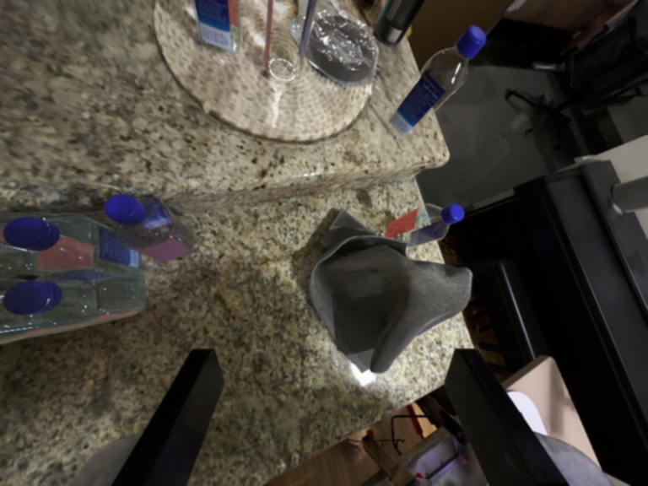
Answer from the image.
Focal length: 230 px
1. which is deeper point 619,154 or point 130,224
Answer in JSON.
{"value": "point 619,154"}
2. What depth does the camera see the grey towel near 378,324 at, in cm? Answer in JSON.
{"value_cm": 46.7}
3. Distance from camera: which is greater, the bottle near 149,236 or point 602,461? Answer in JSON.
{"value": "point 602,461"}
4. Depth of point 166,146 from the viewer, in cm? Answer in JSON.
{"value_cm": 33.4}
5. Under 21 centimetres from the camera, point 361,150? Answer in JSON.
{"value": false}
6. How far away does point 45,60 sit from the point where this was shot, in cm? Answer in JSON.
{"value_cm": 31.2}
7. Tell me the distance from the viewpoint to point 384,401. In cm, please. Answer in JSON.
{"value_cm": 46.5}
